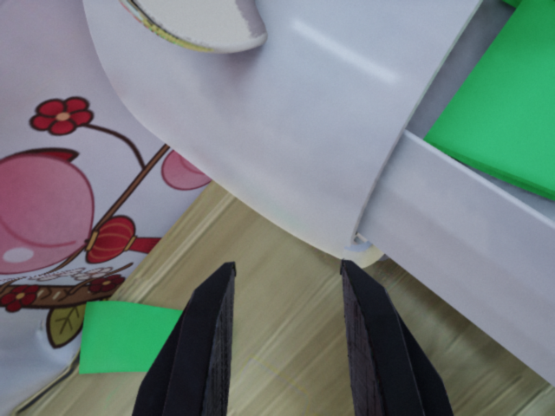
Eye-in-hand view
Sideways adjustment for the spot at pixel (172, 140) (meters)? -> Should be 0.056 m left.
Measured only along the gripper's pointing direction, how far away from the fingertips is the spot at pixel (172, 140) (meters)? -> I'd say 0.088 m.
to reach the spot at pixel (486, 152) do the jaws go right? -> Yes
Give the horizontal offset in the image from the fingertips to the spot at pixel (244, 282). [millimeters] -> 33 mm left, approximately.
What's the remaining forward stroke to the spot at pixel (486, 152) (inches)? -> About 1.3 in along the axis.
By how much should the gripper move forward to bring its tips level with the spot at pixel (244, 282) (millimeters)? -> About 148 mm.
